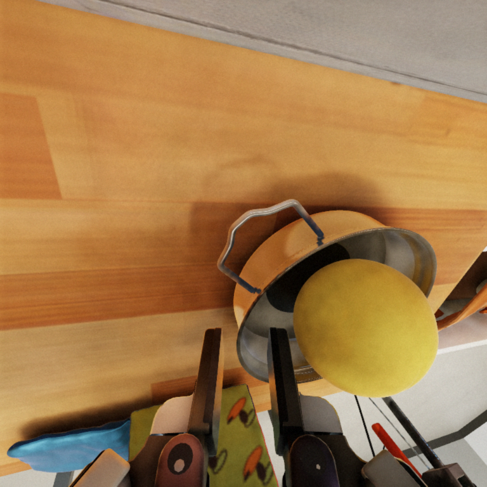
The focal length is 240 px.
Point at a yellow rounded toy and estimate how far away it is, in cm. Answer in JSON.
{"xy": [366, 345], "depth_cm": 8.9}
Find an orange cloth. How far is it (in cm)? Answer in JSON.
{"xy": [463, 314], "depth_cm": 24.5}
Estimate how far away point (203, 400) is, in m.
0.078
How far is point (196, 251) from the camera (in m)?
0.107
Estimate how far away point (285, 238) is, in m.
0.100
